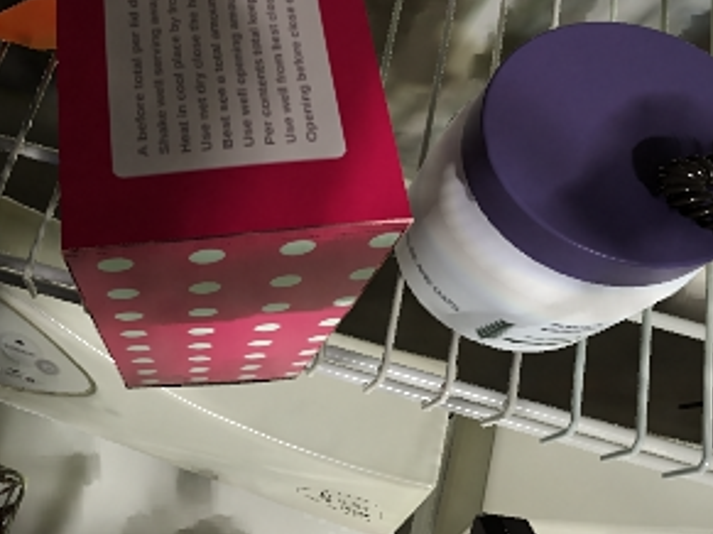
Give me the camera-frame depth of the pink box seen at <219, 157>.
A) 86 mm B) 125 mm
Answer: B)
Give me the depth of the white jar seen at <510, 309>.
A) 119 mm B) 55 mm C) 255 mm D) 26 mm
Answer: C)
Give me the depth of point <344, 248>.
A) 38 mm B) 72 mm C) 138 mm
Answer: C)
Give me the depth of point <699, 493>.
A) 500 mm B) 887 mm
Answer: A)
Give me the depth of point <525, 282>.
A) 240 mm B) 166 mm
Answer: A)
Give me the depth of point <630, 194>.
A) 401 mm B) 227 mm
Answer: B)
